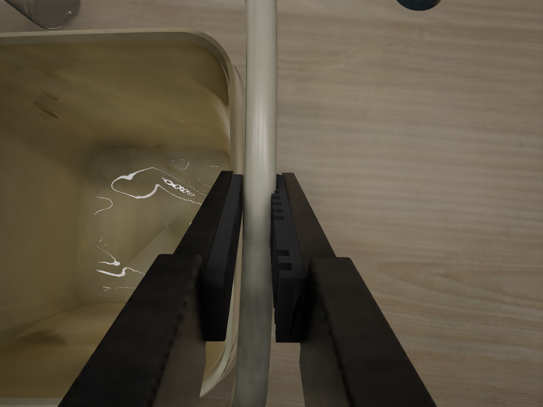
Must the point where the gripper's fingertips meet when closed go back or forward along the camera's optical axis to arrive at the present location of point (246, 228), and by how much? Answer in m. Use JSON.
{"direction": "back", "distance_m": 0.018}

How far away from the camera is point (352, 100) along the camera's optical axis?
28.4cm

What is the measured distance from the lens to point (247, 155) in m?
0.081

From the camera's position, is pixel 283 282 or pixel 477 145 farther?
pixel 477 145

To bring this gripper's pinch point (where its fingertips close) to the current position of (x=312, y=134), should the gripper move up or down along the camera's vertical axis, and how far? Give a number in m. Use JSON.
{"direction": "up", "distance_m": 0.057}

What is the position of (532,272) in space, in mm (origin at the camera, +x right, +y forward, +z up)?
(216, 263, -57)

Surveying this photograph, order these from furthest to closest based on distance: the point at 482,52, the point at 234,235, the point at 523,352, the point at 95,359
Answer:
1. the point at 482,52
2. the point at 523,352
3. the point at 234,235
4. the point at 95,359

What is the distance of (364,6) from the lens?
29.4cm

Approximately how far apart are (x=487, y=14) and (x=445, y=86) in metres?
0.081

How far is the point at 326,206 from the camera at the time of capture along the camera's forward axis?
0.273 metres

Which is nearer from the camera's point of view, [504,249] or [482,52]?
[504,249]

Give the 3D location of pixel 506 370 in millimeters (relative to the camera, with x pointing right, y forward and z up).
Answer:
(188, 254, -134)

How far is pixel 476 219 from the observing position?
0.269m

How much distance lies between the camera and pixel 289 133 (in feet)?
0.923

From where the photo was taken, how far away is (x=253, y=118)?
3.18 inches

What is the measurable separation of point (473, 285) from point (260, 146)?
263mm

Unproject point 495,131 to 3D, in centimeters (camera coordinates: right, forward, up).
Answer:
(19.6, 27.7, 6.3)

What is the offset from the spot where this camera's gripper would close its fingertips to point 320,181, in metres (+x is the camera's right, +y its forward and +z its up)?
(0.047, 0.178, 0.016)

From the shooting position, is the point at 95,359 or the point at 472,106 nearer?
the point at 95,359

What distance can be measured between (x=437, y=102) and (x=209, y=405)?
322mm

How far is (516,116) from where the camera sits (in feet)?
0.914

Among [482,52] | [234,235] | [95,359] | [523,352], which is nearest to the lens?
[95,359]

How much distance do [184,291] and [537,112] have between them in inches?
14.01

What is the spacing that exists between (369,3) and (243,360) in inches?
12.90

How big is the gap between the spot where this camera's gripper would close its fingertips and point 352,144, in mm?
203

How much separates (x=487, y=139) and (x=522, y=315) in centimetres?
15.0

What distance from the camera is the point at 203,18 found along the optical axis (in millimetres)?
297
